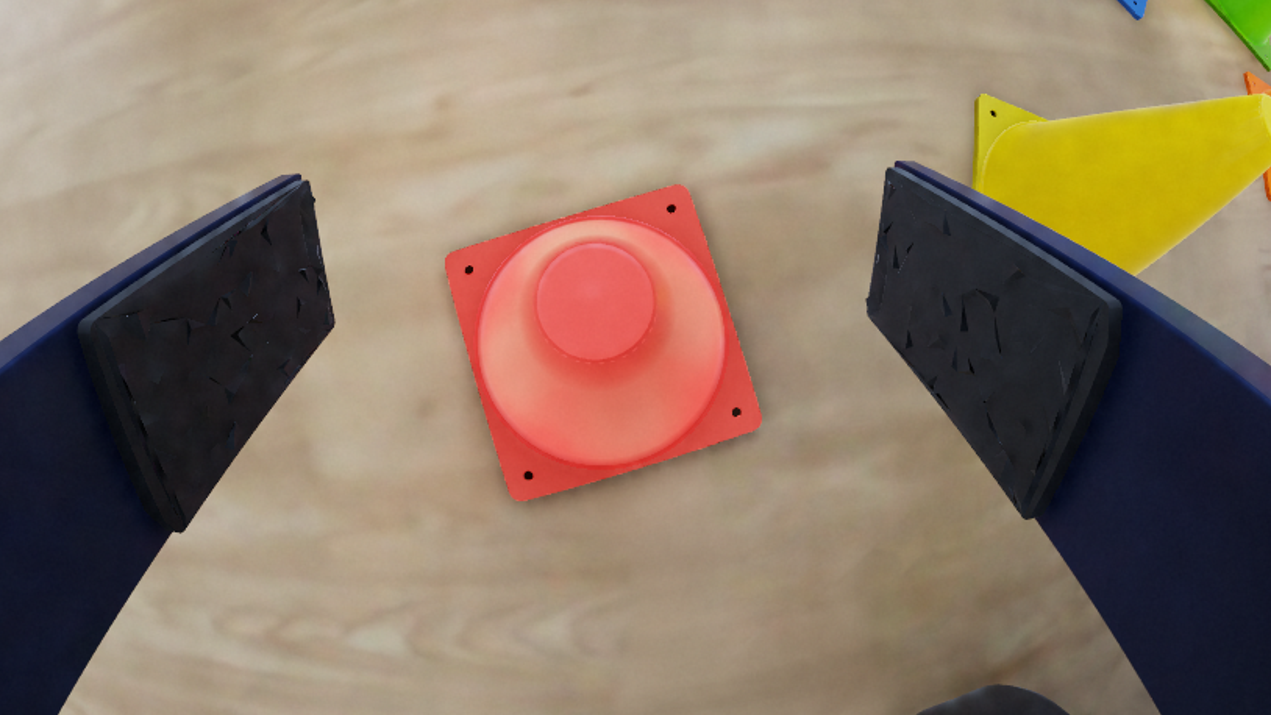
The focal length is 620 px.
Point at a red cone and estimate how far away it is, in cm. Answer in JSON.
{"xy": [567, 303], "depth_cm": 12.7}
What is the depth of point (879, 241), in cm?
8.8
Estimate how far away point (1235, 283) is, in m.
0.292
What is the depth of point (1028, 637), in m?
0.263
